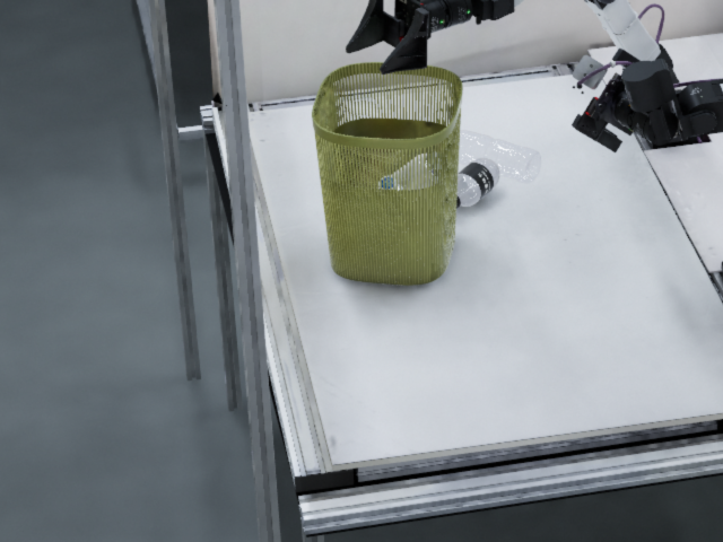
the plastic bottle seen at (471, 192) depth: 4.05 m.
the olive green bin seen at (404, 228) depth: 3.81 m.
the point at (412, 428) depth: 3.56 m.
the point at (51, 376) depth: 5.00 m.
the point at (432, 234) depth: 3.83 m.
the point at (552, 510) depth: 4.56 m.
